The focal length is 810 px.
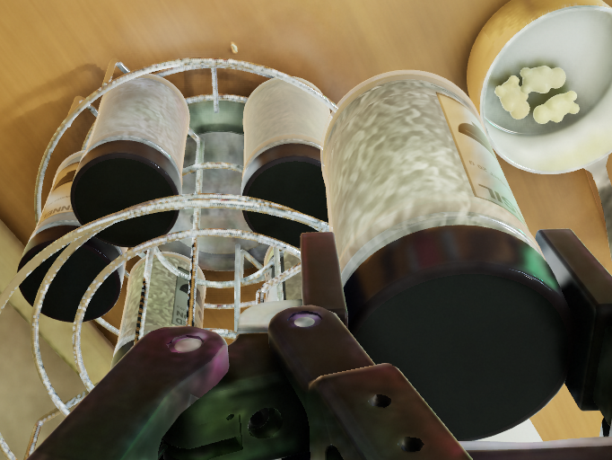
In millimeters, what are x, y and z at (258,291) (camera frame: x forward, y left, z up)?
(320, 19, -25)

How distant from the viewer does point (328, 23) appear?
0.412m

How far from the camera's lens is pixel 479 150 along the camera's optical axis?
0.594ft

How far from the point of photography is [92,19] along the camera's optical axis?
15.92 inches

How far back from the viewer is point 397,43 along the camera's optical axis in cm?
41.9

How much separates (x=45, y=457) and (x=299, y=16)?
0.341 m

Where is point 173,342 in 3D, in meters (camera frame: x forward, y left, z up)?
(0.121, 0.020, -0.017)

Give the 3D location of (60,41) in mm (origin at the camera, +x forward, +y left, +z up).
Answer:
(409, 121, 92)

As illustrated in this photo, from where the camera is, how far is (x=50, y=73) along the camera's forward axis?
41.7 cm

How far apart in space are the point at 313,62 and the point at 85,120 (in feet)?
0.402

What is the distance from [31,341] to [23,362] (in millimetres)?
106

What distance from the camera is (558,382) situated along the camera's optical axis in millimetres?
151

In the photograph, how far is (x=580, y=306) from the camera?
0.471 ft

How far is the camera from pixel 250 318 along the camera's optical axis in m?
0.138

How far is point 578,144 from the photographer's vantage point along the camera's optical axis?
0.430 m
